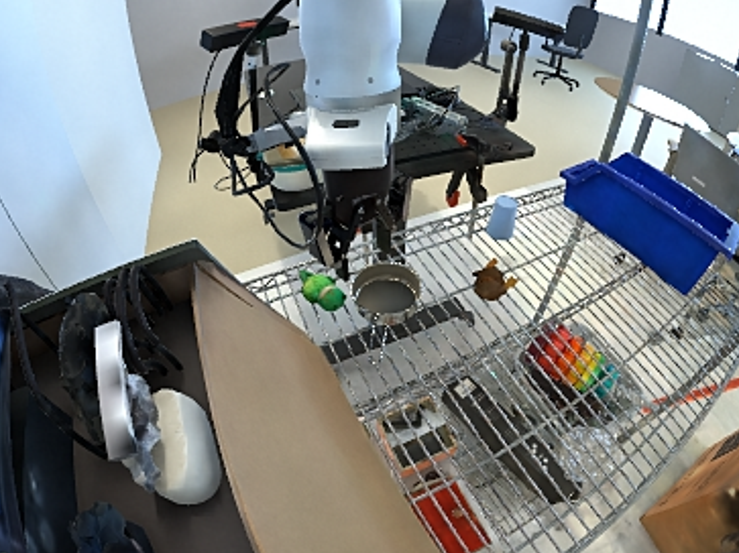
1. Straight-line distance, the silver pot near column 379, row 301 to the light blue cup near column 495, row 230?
The 3D distance between the silver pot near column 379, row 301 and the light blue cup near column 495, row 230 comes to 23.7 cm.
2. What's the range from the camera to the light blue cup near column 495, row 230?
The light blue cup near column 495, row 230 has a depth from the camera of 57.8 cm.
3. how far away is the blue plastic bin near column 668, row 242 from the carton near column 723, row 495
The 3D distance between the carton near column 723, row 495 and the blue plastic bin near column 668, row 242 comes to 68.7 cm.
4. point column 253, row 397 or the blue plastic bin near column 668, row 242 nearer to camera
For point column 253, row 397 versus the blue plastic bin near column 668, row 242, closer to the camera is point column 253, row 397.
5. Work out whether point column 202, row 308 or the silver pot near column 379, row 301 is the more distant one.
Of point column 202, row 308 and the silver pot near column 379, row 301, the one sitting further away is the silver pot near column 379, row 301.
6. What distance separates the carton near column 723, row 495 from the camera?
The carton near column 723, row 495 sits 45.3 cm from the camera.
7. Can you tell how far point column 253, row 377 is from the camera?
The scene depth at point column 253, row 377 is 25.9 cm.
